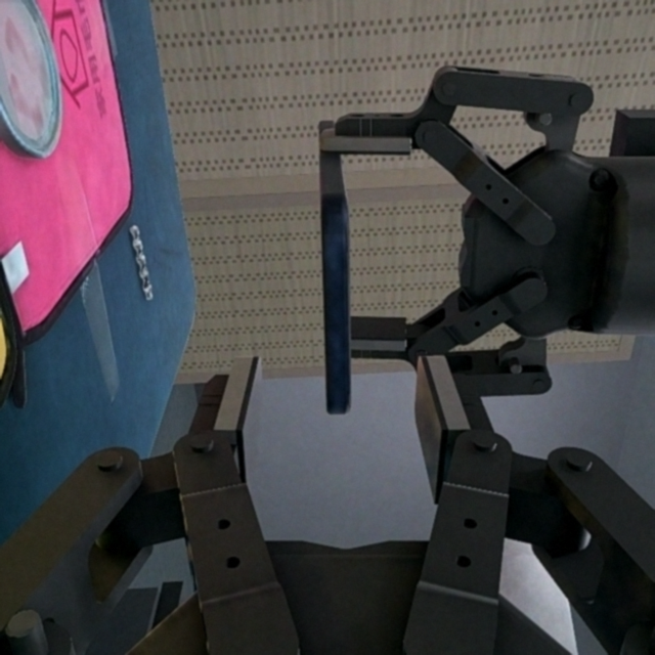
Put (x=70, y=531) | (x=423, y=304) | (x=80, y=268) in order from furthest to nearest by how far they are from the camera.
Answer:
(x=423, y=304) > (x=80, y=268) > (x=70, y=531)

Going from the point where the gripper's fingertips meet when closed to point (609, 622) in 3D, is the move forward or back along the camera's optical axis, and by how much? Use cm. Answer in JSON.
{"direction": "back", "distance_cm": 6.0}

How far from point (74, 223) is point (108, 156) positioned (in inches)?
4.43

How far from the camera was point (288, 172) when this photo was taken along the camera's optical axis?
140.1 centimetres

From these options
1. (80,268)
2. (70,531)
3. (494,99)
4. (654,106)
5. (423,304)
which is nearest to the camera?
(70,531)

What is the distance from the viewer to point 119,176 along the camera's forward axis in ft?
1.93

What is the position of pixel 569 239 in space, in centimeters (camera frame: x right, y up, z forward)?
(10.0, 3.6, 27.3)

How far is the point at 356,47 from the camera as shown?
4.060ft

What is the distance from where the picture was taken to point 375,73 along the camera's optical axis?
127.0 cm

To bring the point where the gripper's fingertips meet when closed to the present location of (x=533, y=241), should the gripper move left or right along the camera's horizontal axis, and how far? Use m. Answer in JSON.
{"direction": "right", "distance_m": 0.080}

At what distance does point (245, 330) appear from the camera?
162.2 centimetres

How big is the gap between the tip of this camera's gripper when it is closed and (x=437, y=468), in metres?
0.04

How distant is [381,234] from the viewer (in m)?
1.49

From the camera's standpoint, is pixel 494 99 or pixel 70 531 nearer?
pixel 70 531

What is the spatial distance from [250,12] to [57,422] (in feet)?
3.23

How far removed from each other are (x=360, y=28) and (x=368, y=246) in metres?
0.47

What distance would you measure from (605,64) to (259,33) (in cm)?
66.4

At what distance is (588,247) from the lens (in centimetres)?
27.2

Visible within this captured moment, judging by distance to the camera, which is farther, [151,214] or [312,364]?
[312,364]

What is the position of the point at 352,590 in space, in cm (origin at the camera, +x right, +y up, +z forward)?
(0.4, -4.3, 10.9)

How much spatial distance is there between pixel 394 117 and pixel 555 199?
0.238 ft

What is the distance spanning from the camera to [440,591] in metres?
0.10

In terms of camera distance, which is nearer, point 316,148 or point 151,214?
point 151,214

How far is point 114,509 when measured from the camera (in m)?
0.13

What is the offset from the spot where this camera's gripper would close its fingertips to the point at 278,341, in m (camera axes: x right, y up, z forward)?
(-0.124, -0.016, 1.460)

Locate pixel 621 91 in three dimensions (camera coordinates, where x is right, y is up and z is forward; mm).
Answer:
(583, 467, 1309)

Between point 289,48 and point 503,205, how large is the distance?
108.9 centimetres
